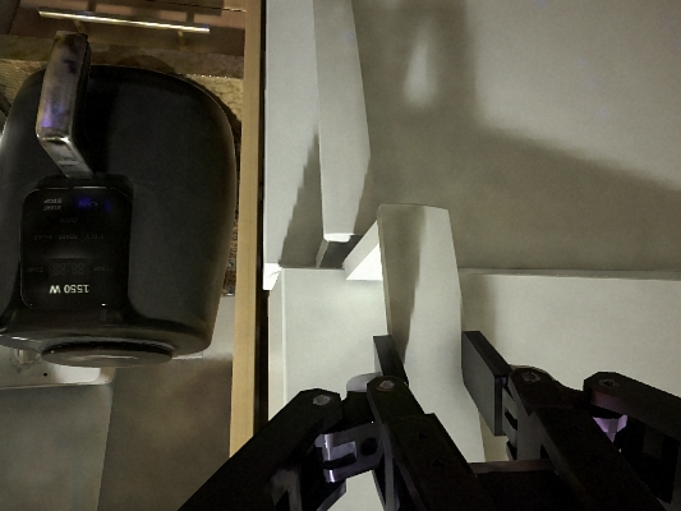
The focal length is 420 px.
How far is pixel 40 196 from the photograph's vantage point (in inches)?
16.39

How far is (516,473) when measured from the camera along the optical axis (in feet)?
0.287

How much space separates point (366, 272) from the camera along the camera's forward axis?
0.755 ft

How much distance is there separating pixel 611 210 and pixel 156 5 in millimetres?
649

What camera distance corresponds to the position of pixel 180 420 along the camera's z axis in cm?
95.8

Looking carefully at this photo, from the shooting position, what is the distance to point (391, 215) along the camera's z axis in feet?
0.591

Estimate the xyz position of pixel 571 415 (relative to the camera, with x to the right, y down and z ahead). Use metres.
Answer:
(0.052, 0.036, 0.093)

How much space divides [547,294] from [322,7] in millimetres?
278

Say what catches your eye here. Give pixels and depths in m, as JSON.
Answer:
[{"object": "black air fryer", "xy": [77, 262], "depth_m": 0.408}]

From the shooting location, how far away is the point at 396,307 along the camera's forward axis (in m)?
0.167

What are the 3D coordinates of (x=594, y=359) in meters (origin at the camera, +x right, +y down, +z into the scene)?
(0.164, 0.067, 0.270)

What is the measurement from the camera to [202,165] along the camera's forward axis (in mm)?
501

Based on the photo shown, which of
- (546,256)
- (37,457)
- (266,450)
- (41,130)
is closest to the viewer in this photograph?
(266,450)

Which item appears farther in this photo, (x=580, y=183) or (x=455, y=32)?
(x=455, y=32)

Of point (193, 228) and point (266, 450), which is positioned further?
point (193, 228)

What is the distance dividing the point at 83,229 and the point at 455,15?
44.3 centimetres

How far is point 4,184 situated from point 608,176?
61.6 centimetres

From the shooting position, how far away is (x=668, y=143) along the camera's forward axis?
43.8 centimetres
